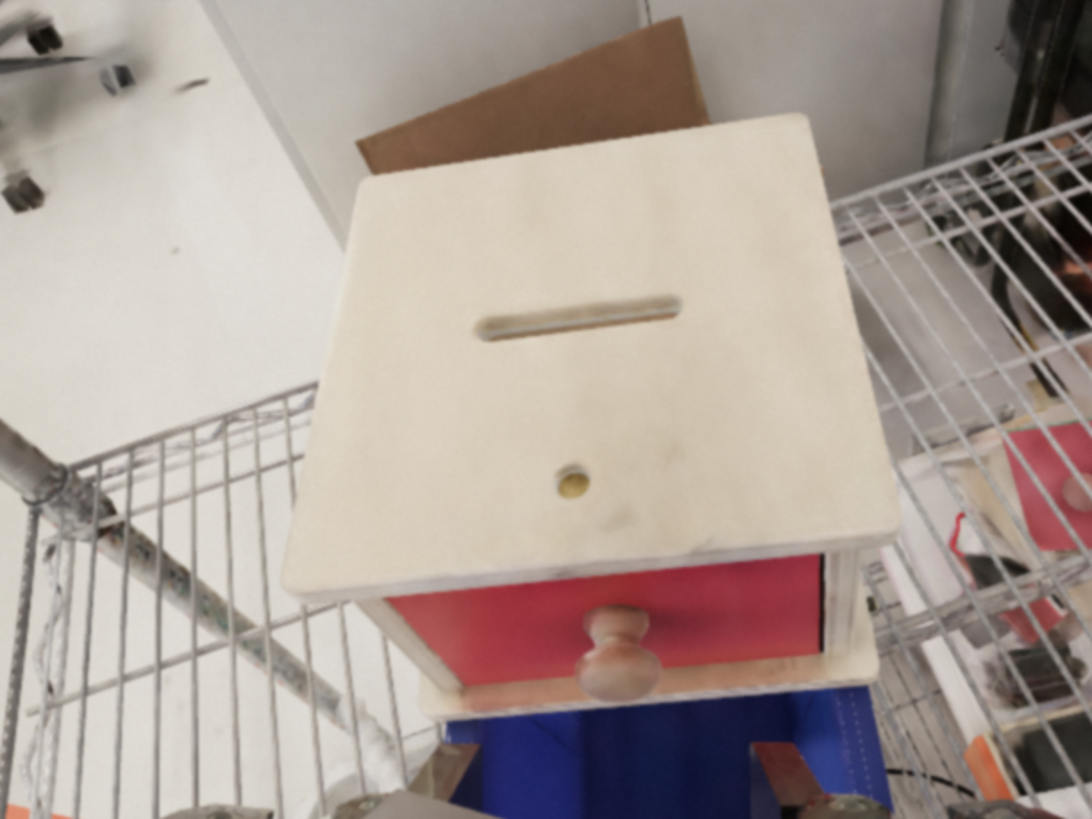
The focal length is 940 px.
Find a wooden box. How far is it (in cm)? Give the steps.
Pixel: (572, 419)
Endpoints: (300, 477), (873, 392)
Span in pixels = sqrt((873 - 300)^2 + (477 - 392)^2) = 579 px
Real span: about 14.9 cm
Depth = focal length * real span / span in pixels = 940 * 14.9 / 579 = 24.2 cm
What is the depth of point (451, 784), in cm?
14.1
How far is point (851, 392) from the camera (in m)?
0.234
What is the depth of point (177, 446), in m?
0.598
